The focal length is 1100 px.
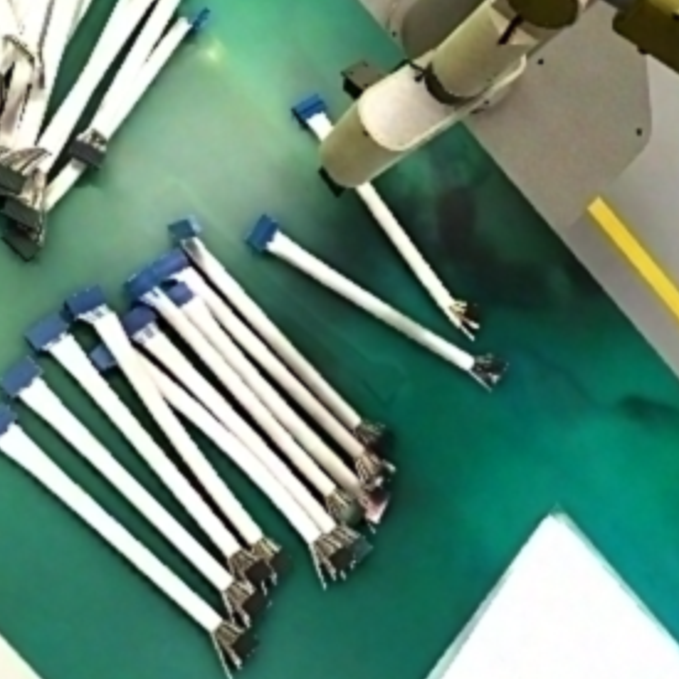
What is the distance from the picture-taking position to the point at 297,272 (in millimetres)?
886

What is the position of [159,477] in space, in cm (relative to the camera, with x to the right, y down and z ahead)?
(-12.6, 9.7, 81.3)

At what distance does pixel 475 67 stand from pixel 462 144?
276 millimetres

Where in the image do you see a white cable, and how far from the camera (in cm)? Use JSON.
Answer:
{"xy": [418, 267], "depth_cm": 91.5}

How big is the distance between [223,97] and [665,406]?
0.48 meters

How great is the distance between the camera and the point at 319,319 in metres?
0.88

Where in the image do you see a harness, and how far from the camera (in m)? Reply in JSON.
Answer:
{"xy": [117, 339], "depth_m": 0.804}

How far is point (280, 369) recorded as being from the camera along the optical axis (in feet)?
2.79

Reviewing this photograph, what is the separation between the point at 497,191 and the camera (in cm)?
97.4

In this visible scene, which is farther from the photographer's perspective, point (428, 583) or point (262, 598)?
point (428, 583)

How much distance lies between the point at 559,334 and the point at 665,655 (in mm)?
284

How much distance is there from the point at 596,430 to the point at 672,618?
0.17 m

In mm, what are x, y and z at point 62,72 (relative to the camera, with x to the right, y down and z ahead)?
(-208, -203, 849)

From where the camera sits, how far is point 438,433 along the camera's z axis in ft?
2.96

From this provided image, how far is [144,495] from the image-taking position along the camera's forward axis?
0.80 metres

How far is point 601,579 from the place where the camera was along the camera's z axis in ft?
3.03

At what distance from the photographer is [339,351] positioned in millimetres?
885
